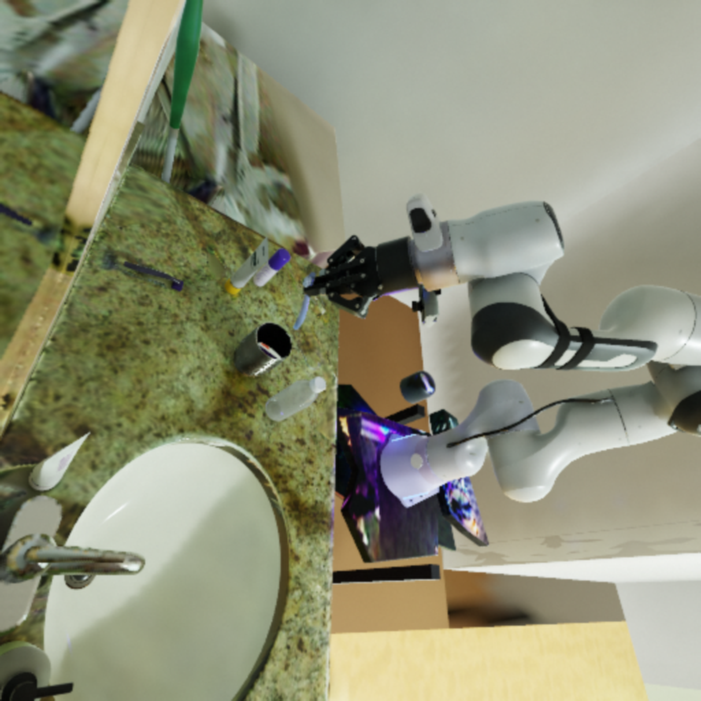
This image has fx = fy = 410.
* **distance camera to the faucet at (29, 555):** 0.427 meters
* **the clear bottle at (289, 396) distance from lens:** 0.768 meters
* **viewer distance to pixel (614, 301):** 0.626 meters
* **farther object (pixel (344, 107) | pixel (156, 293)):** pixel (344, 107)
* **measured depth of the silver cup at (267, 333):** 0.830 meters
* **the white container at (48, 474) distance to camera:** 0.488 meters
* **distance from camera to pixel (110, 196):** 0.690 meters
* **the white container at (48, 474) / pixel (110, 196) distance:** 0.454 meters
